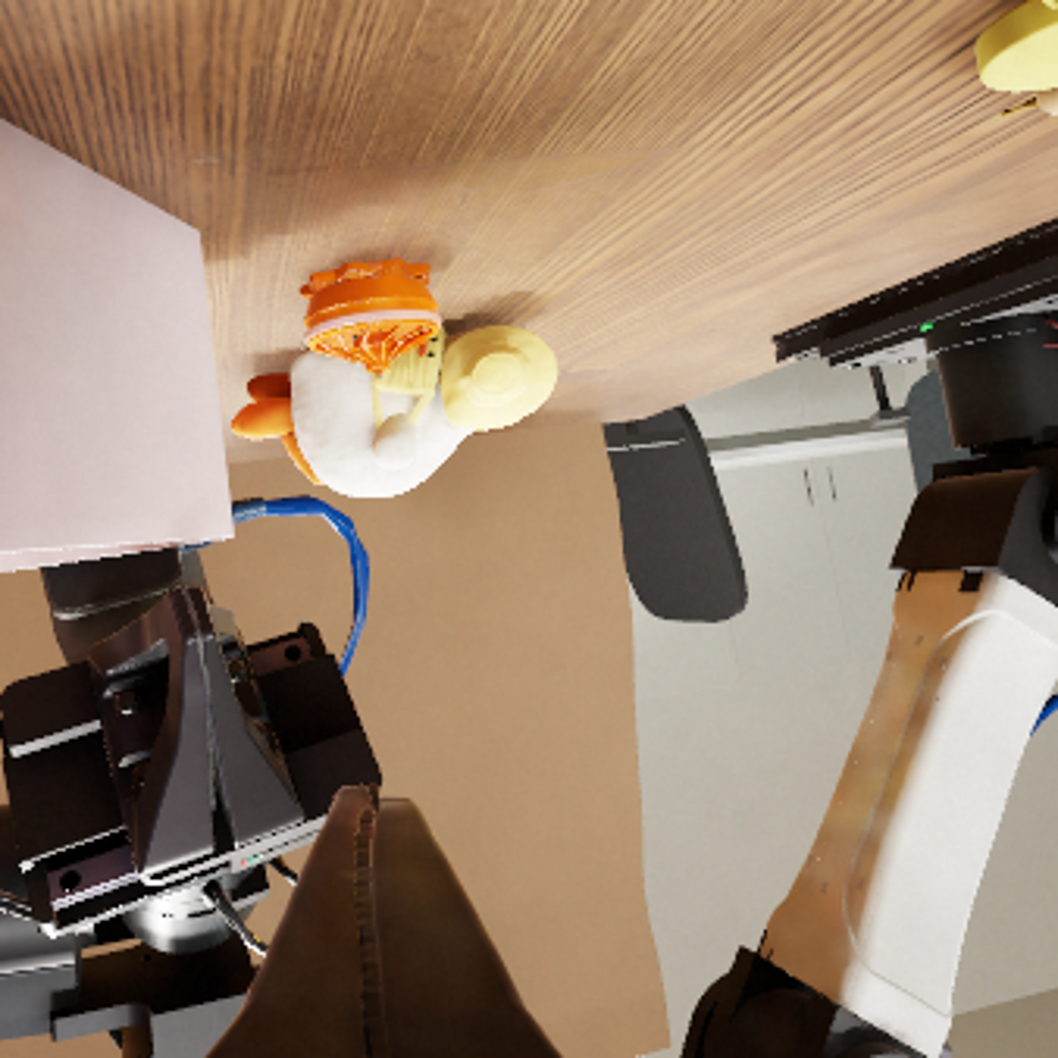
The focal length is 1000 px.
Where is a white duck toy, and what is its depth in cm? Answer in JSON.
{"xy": [477, 389], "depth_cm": 44.8}
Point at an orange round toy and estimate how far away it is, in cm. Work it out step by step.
Location: (345, 323)
Edge pixels: (307, 327), (434, 311)
Apparent size = √((434 − 307)² + (327 − 311)²) = 128 px
Actual size ≈ 4.6 cm
Depth = focal length × actual size ÷ apparent size = 1000 × 4.6 ÷ 128 = 35.9 cm
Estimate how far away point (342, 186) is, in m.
0.284
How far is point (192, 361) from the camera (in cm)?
28.3
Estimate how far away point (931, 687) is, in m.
0.445
